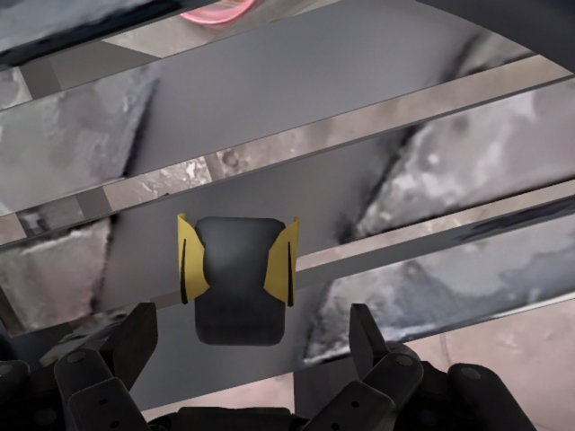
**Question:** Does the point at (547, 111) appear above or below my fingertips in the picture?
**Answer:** Above

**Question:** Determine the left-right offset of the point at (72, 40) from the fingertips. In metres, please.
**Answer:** Left 0.099 m

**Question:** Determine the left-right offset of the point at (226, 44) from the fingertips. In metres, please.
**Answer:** Left 0.014 m

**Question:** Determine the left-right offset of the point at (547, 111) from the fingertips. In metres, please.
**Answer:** Right 0.151 m

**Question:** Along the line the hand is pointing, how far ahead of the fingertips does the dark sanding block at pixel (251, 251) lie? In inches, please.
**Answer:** 0.6 in

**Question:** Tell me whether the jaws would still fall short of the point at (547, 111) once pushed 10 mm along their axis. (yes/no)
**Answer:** Yes

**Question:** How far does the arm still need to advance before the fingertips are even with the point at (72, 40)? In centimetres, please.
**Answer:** 4.6 cm

